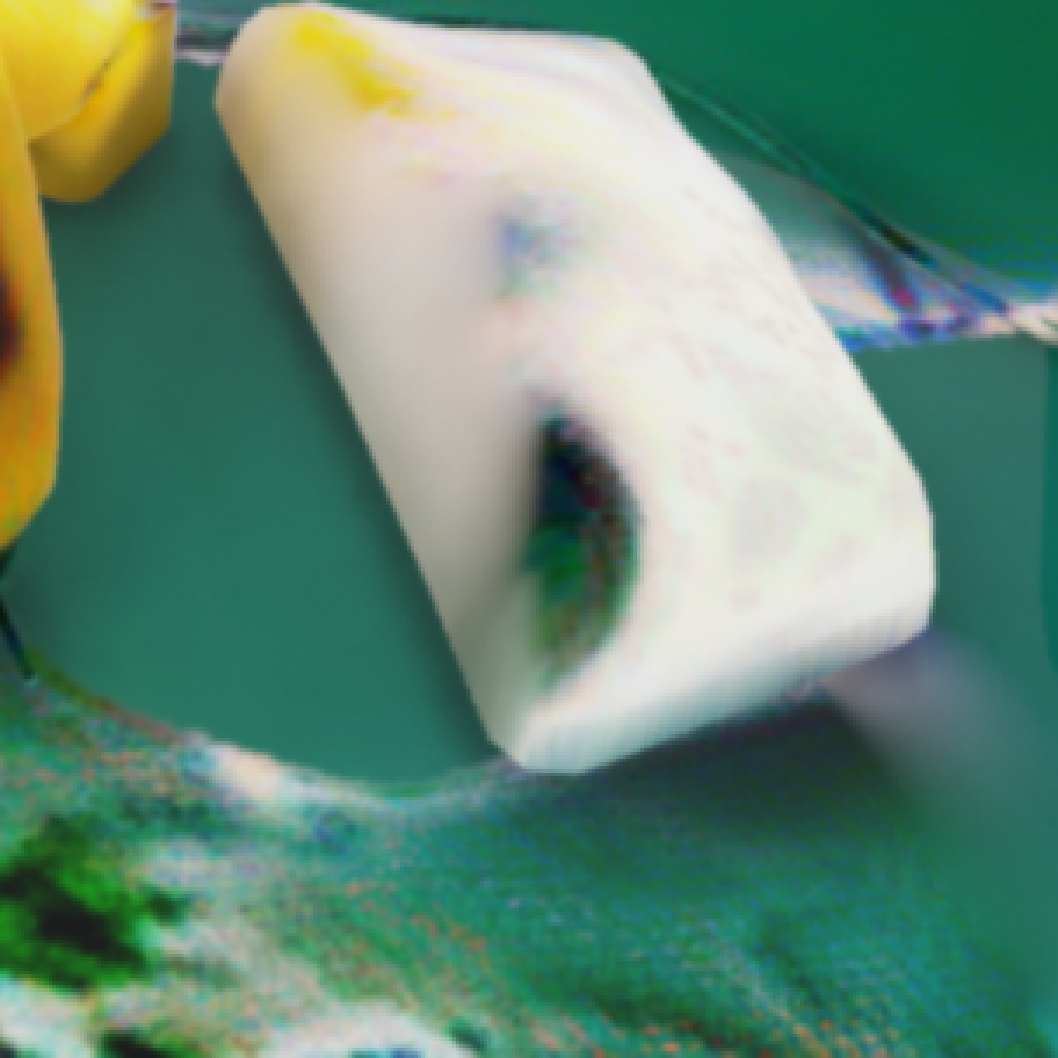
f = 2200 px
**Question:** Looking at the white rounded block @ (579, 335), how wide is it (cm)?
**Answer:** 9.9cm.

**Question:** Tell me how far into the scene the white rounded block @ (579, 335) sits, measured from the camera. Give it in cm.
**Answer:** 43.0cm.

